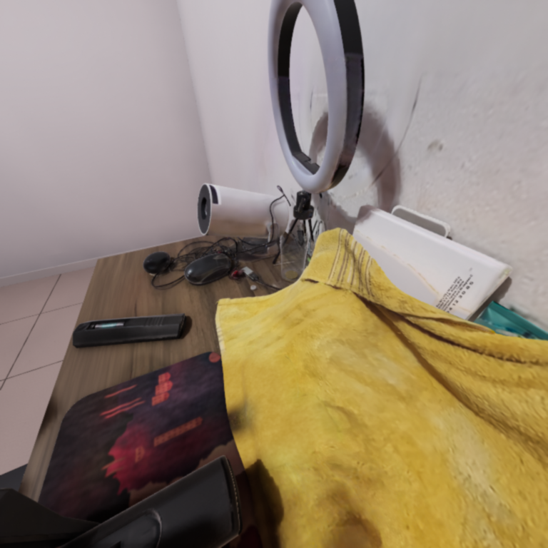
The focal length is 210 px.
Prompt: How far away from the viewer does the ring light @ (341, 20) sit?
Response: roughly 16.2 cm

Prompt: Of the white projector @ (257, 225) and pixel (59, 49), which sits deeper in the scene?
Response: pixel (59, 49)

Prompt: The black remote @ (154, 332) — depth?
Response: roughly 32.3 cm

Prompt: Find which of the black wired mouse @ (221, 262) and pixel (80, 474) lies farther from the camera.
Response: the black wired mouse @ (221, 262)

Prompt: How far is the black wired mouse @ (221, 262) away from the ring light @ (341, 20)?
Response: roughly 36.6 cm

